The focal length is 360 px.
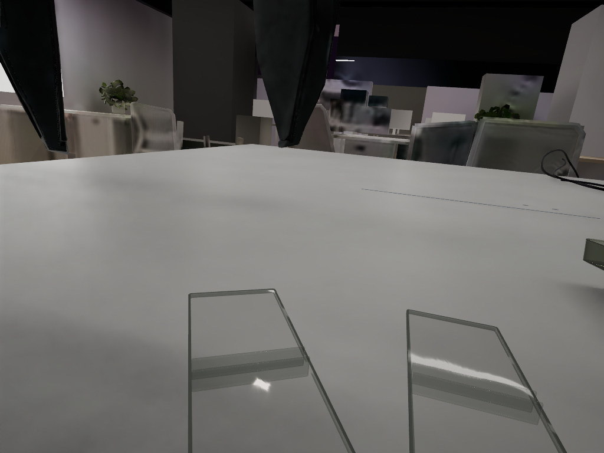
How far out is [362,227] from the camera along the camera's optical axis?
31.3 centimetres

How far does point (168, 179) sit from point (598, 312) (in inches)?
17.17

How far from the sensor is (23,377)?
113mm

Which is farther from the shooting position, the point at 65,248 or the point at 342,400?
the point at 65,248

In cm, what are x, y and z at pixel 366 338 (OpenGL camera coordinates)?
(2.7, -4.6, -15.0)

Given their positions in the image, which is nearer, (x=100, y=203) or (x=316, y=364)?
(x=316, y=364)

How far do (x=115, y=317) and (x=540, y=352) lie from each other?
17.7 centimetres

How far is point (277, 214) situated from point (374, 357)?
0.21m

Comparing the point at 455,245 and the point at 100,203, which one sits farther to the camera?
the point at 100,203

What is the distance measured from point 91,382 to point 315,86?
11.3 cm

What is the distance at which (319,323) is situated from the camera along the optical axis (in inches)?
6.21

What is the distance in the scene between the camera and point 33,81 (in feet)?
0.21

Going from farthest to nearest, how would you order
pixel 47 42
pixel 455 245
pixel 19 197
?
pixel 19 197 > pixel 455 245 > pixel 47 42

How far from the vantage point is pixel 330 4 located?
0.299 feet

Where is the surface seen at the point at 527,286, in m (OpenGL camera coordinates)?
(0.135, -0.036, -0.217)

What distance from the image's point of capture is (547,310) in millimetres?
188

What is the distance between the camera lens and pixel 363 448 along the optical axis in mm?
98

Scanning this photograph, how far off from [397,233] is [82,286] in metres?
0.23

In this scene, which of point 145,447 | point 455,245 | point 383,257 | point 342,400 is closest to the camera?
point 145,447

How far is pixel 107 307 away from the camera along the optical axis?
156 millimetres

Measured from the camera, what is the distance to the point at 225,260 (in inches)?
8.57

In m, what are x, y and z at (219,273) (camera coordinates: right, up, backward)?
(-0.046, -0.026, -0.199)

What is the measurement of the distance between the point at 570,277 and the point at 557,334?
0.10m
